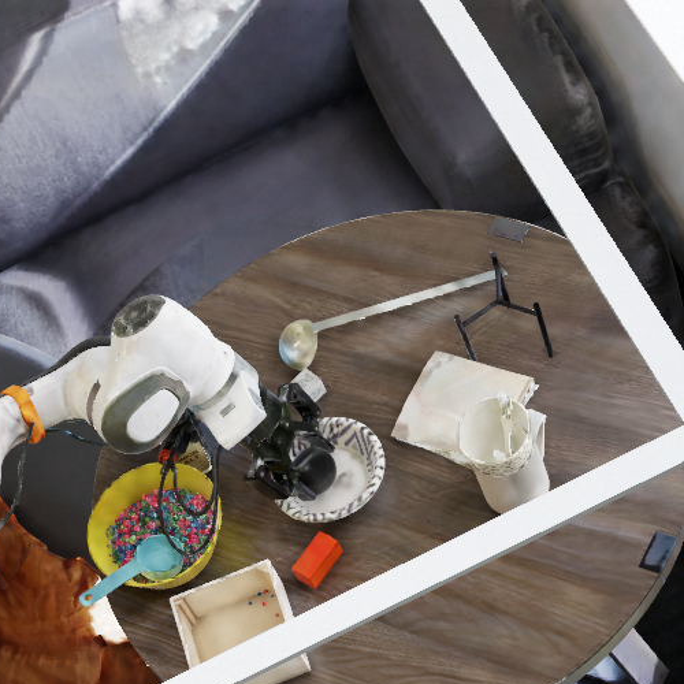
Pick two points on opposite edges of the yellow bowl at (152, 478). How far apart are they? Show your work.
True size ≈ 14.3 cm
Edge pixels: (93, 562), (143, 465)
Apparent size = √((143 - 93)² + (562 - 465)²) = 109 px
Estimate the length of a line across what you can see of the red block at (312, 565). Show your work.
True size ≈ 6.4 cm
Edge pixels: (301, 581), (332, 539)
Apparent size = √((332 - 301)² + (581 - 539)²) = 52 px
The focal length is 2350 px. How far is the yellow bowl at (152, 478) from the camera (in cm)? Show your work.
Distance from the camera = focal length × true size / apparent size = 2350 × 14.3 / 109 = 308.3 cm
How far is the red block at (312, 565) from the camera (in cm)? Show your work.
Distance from the camera = focal length × true size / apparent size = 2350 × 6.4 / 52 = 289.2 cm
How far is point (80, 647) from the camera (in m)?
3.48
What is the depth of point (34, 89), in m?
3.95
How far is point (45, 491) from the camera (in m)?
3.62
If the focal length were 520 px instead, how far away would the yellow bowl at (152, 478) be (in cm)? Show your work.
Distance from the camera = focal length × true size / apparent size = 520 × 14.3 / 109 = 68.2 cm
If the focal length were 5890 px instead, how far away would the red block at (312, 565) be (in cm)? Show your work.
Distance from the camera = focal length × true size / apparent size = 5890 × 6.4 / 52 = 724.9 cm
